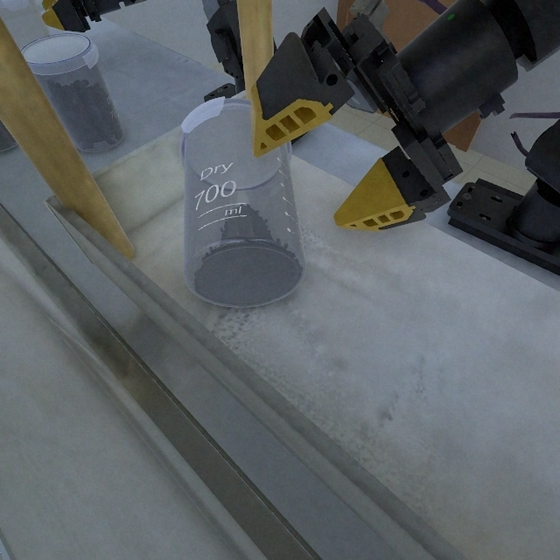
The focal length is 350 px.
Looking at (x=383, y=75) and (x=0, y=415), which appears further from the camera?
(x=383, y=75)

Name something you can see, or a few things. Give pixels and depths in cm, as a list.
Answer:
- clear jar (243, 224): 21.4 cm

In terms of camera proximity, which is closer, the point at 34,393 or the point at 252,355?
the point at 34,393

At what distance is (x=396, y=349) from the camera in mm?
254

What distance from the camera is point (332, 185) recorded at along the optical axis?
0.358 metres

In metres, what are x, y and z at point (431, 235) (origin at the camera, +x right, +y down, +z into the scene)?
(0.137, -0.040, 0.316)

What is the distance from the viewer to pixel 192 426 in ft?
1.030

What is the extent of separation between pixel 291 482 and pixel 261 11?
0.390 meters

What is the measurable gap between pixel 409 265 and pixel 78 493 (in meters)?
0.275

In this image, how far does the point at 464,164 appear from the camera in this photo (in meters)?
1.765

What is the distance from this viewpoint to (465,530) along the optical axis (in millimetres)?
193

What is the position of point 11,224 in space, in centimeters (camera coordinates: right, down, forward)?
(-35.7, -7.4, 46.4)

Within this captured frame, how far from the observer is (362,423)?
0.226m

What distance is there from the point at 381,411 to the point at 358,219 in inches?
5.76

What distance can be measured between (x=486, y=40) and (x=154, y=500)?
0.260 metres

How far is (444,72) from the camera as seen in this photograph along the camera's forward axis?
0.622ft

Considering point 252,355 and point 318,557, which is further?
point 318,557

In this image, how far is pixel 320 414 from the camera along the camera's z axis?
23.0 centimetres
